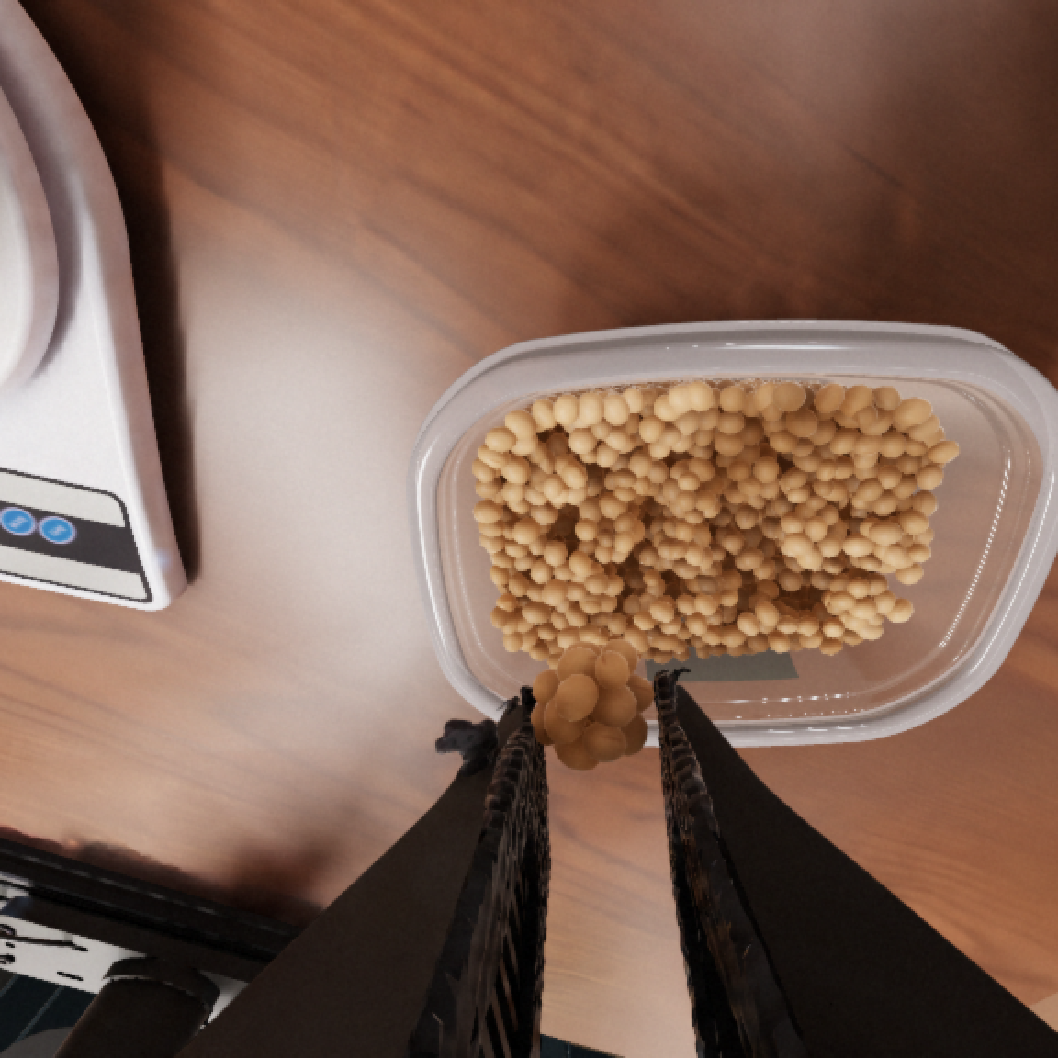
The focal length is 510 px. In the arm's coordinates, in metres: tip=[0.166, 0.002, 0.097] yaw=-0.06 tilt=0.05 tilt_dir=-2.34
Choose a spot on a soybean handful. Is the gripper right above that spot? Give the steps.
Soybean handful: pixel (524, 526)
Spot straight below the gripper: (598, 557)
Offset right in the image ≈ -0.021 m
Offset up in the image ≈ 0.013 m
Image right, in the arm's axes = (cos(yaw), sin(yaw)) = (cos(-0.06), sin(-0.06)) = (0.998, -0.060)
Image up, in the arm's axes = (-sin(yaw), cos(yaw)) = (0.060, 0.998)
Move = offset right × image right + offset up × image up = -0.021 × (0.998, -0.060) + 0.013 × (0.060, 0.998) = (-0.020, 0.014) m
New position = tip + move = (0.166, 0.002) + (-0.020, 0.014) = (0.146, 0.016) m
Length of the move = √((-0.020)² + 0.014²) = 0.024 m
Lined up (within 0.02 m)? 0.024 ≥ 0.02, so no
